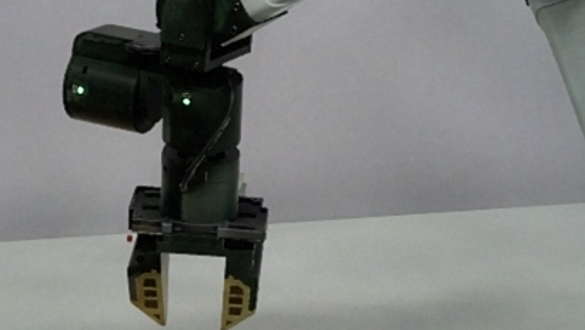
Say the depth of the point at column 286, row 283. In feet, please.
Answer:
5.6
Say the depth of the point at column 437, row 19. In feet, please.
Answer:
6.4
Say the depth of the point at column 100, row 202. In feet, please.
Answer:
6.4
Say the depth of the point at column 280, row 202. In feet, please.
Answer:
6.4
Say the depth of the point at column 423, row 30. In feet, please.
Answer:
6.4
